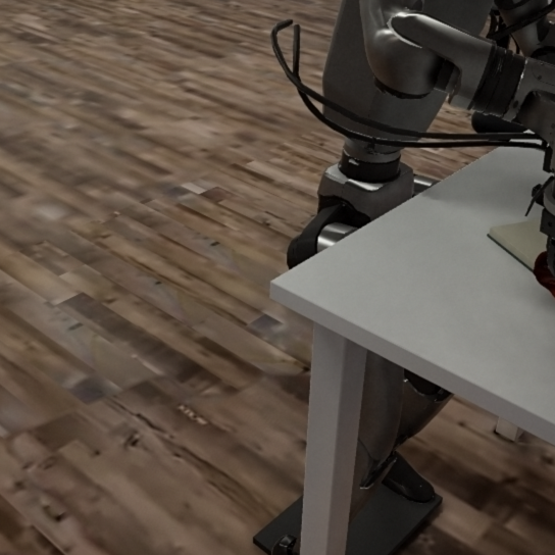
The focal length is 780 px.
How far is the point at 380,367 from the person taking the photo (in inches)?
43.72

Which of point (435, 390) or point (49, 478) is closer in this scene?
point (435, 390)

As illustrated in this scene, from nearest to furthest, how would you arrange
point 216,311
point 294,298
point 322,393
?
1. point 294,298
2. point 322,393
3. point 216,311

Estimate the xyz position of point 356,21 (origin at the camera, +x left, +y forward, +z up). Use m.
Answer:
(-0.099, 0.980, 0.320)

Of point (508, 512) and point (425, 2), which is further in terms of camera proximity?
point (508, 512)

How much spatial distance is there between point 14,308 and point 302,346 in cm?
78.7

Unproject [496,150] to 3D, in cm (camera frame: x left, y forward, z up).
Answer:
(-34.8, 123.9, 20.2)

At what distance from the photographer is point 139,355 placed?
195.6 cm

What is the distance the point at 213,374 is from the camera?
1907 millimetres

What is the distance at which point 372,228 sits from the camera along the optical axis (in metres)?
1.005

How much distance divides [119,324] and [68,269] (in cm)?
32.6

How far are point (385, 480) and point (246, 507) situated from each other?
29.2 cm

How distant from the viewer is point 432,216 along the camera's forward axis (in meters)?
1.038

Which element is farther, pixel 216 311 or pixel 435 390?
pixel 216 311

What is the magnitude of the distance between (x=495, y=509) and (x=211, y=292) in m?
0.994

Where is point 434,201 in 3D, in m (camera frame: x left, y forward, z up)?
(-0.217, 1.076, 0.105)

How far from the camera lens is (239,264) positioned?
235.1 centimetres

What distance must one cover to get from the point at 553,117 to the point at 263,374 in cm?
129.4

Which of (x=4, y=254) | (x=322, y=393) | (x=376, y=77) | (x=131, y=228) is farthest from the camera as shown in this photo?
(x=131, y=228)

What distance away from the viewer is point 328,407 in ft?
3.215

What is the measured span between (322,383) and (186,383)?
95.7 centimetres

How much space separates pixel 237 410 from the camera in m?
1.802

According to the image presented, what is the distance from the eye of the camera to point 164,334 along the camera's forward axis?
2037 mm
